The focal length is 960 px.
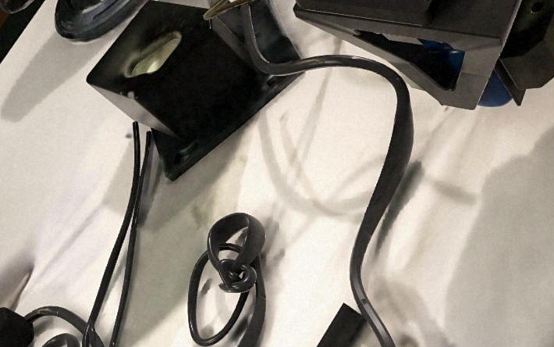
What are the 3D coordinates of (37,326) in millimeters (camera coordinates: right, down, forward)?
(-134, 85, 538)

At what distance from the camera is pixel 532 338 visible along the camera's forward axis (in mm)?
339

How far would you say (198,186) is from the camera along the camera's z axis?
51.4 cm

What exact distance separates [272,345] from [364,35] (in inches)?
6.45

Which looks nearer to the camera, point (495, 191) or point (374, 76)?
point (495, 191)

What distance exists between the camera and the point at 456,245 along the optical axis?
0.383m

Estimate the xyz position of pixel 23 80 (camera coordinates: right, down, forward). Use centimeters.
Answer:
(-18.8, -6.8, 72.2)

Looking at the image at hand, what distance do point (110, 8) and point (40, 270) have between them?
0.200 metres

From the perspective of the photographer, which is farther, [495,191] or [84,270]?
[84,270]

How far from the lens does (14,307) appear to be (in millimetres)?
562

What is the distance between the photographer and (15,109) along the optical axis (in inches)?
27.75

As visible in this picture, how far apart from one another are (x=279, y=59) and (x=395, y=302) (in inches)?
7.23

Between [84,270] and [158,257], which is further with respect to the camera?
[84,270]

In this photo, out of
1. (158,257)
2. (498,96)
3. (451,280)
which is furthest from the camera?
(158,257)

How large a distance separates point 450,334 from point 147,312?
17.9 cm

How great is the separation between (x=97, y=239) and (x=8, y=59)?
0.271m

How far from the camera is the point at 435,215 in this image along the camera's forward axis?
0.399m

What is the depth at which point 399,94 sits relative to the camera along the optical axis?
0.415 meters

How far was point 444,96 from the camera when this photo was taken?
1.119 ft

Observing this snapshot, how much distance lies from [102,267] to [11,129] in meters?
0.204

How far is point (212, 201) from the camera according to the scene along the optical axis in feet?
1.638

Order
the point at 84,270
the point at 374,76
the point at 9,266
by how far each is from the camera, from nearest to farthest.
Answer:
1. the point at 374,76
2. the point at 84,270
3. the point at 9,266

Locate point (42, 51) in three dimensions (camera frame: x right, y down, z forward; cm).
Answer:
(-17.6, -9.1, 72.9)
